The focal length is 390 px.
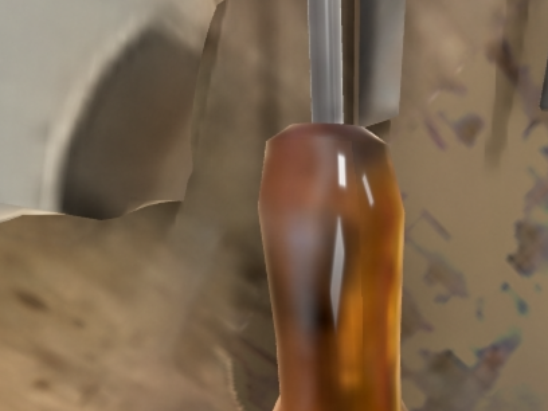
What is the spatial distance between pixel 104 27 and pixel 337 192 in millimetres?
44

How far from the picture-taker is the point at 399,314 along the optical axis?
7.1 centimetres

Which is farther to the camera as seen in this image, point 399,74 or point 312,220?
point 399,74

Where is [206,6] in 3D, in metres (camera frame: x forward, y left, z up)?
(0.097, 0.013, 0.042)

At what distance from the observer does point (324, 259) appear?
6.3 centimetres

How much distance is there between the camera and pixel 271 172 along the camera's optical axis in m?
0.070

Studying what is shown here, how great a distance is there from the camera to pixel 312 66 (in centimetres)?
7.3

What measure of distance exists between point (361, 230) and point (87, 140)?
0.049 meters

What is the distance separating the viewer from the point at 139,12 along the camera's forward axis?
0.075m

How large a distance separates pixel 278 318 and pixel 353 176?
0.099 feet

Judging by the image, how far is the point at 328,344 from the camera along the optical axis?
65 mm

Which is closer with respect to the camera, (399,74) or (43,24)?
(43,24)

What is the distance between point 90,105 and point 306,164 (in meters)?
0.037

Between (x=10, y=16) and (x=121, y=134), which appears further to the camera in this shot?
(x=121, y=134)

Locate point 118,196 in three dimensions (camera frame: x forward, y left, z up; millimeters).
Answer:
(85, 30, 1)

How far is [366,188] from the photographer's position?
0.064 meters

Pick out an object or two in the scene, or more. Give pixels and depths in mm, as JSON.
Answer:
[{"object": "orange handled screwdriver", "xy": [337, 344], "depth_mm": 64}]

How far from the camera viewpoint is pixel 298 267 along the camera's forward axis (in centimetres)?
6.6
